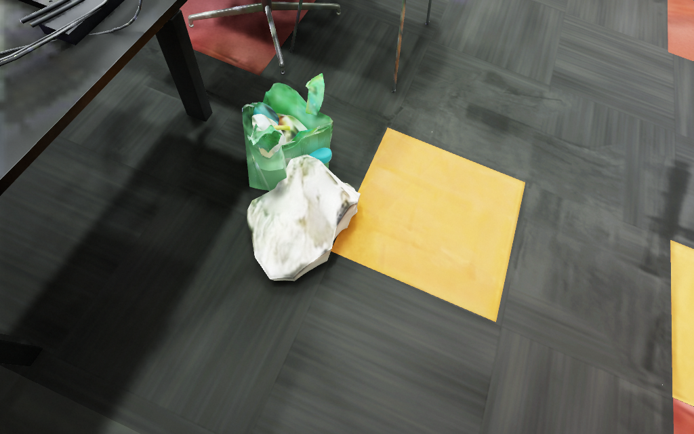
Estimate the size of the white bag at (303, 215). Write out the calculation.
True size ≈ 36.5 cm
Edge pixels: (259, 263), (338, 179)
Size in pixels = sqrt((338 - 259)^2 + (263 - 179)^2) = 115 px
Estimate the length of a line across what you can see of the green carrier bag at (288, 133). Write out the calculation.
True size ≈ 29.2 cm
Edge pixels: (245, 142), (333, 124)
Size in pixels = sqrt((333 - 245)^2 + (142 - 124)^2) = 90 px
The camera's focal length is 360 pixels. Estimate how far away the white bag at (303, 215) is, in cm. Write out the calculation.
Distance from the camera = focal length * true size / size in pixels = 360 * 36.5 / 115 = 114.3 cm
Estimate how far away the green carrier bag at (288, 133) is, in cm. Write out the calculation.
Distance from the camera = focal length * true size / size in pixels = 360 * 29.2 / 90 = 116.8 cm
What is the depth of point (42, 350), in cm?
104.2
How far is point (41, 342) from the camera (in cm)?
104.9
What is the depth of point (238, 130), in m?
1.442
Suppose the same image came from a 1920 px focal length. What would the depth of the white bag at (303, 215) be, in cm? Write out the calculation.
Distance from the camera = focal length * true size / size in pixels = 1920 * 36.5 / 115 = 609.4 cm
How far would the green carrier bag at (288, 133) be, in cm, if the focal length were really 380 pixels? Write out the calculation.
Distance from the camera = focal length * true size / size in pixels = 380 * 29.2 / 90 = 123.3 cm
